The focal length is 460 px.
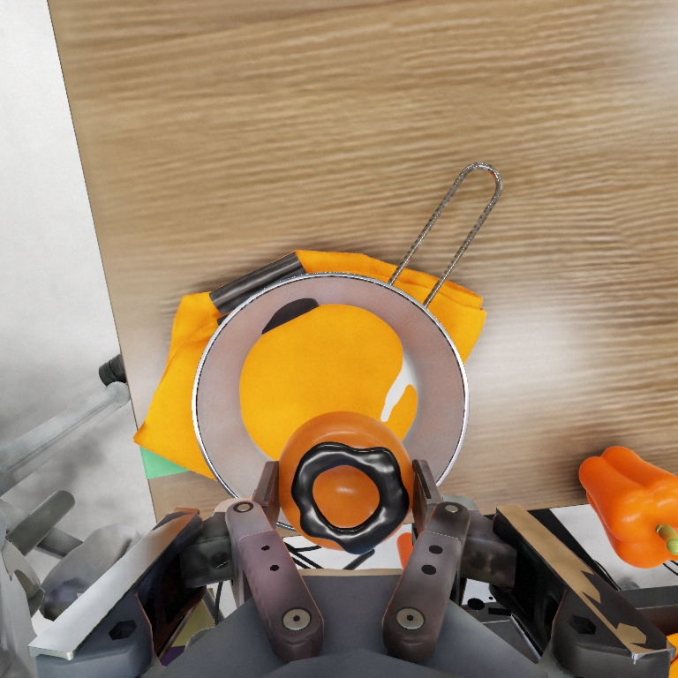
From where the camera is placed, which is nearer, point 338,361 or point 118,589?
point 118,589

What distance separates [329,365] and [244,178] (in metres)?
0.108

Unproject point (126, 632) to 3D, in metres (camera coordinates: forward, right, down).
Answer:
(0.107, -0.049, 0.068)

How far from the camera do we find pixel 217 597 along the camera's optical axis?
68.7 cm

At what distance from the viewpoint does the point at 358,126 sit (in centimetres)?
23.8

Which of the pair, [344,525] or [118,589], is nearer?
[118,589]

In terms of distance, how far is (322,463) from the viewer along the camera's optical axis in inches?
7.32

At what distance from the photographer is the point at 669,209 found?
0.817ft

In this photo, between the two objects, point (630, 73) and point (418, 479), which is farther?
point (630, 73)

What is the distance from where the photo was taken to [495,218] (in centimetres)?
24.8

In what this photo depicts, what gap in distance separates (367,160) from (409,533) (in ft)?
1.176

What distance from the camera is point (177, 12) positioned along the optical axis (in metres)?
0.226

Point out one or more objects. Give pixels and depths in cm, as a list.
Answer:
- bell pepper (649, 524): 22.5 cm
- silver pan (442, 415): 24.0 cm

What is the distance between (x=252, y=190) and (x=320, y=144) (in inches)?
1.70

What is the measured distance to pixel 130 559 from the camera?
128mm

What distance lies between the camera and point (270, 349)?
0.241 meters

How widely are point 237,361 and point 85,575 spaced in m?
0.785

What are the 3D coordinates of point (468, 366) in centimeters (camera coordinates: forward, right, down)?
(26.5, 7.4, 1.6)
